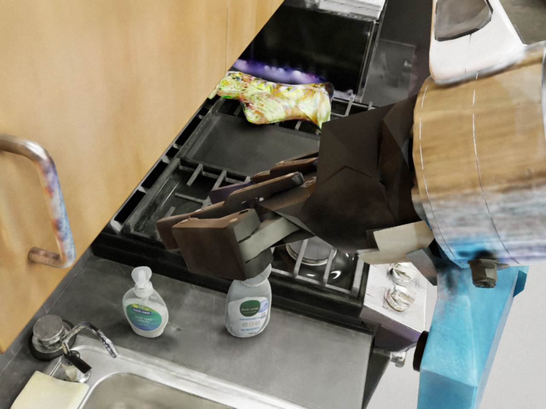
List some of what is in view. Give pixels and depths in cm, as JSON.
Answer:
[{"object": "clear soap dispenser", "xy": [150, 315], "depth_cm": 88.7}]

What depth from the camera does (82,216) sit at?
0.399 metres

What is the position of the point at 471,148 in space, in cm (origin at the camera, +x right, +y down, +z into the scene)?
(7.0, -2.0, 17.3)

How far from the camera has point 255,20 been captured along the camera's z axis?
0.755m

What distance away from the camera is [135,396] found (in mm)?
926

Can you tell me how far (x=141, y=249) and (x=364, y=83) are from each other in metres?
0.882

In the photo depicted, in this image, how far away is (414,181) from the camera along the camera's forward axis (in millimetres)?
201

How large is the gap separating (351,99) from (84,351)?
1.008 metres

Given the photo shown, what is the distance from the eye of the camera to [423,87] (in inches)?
7.89

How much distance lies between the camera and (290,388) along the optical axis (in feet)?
2.899

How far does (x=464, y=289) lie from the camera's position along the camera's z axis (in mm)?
212

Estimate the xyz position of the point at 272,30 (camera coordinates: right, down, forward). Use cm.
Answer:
(-0.1, -52.6, 149.2)

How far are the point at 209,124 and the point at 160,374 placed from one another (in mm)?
676

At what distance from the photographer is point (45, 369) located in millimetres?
863

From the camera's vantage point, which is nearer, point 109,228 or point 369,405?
point 109,228

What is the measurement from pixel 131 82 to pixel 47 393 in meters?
0.615

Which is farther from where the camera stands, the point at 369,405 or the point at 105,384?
the point at 369,405

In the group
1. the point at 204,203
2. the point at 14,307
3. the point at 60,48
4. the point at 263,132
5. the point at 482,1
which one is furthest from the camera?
the point at 263,132
